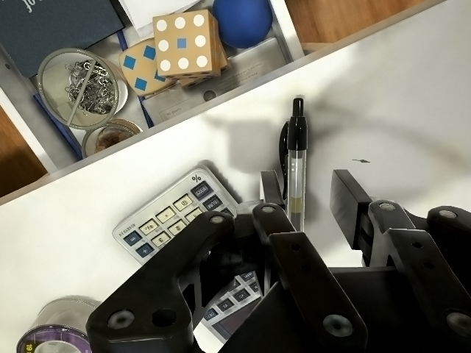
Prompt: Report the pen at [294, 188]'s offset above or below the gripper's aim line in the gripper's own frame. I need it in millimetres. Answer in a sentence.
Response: It's 10 millimetres down.

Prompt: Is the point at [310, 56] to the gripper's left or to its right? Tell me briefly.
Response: Confirmed: right.

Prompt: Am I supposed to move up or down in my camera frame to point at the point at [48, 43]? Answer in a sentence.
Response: That's a move up.

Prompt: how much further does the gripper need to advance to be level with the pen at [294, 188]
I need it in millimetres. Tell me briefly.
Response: About 19 millimetres, forward only.

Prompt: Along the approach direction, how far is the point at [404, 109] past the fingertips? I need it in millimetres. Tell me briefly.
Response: The point at [404, 109]: 36 millimetres.

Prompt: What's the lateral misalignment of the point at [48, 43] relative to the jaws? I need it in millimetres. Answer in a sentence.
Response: That's 237 millimetres left.

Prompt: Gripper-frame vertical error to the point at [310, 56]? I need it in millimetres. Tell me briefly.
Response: 57 millimetres up relative to the gripper axis.

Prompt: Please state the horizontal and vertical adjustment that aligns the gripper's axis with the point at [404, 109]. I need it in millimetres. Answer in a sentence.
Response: That's 61 millimetres right and 30 millimetres up.

